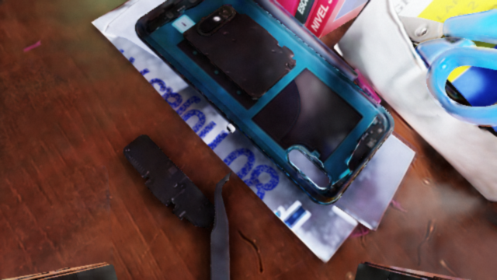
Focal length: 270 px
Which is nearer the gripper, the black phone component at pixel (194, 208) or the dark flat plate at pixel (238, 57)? the black phone component
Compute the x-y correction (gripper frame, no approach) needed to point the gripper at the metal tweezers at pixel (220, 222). left: 10mm and down: 27mm
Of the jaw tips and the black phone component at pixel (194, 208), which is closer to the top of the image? the black phone component at pixel (194, 208)
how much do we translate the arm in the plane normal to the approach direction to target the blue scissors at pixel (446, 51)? right: 88mm and up: 57mm
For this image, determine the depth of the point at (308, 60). about 181mm
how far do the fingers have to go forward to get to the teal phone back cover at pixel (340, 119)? about 99mm
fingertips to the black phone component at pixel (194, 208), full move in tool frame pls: left: 25mm, down: 23mm and forward: 56mm
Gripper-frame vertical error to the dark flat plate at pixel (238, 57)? up: 50mm
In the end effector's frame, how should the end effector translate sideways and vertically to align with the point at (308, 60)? right: 45mm and up: 47mm
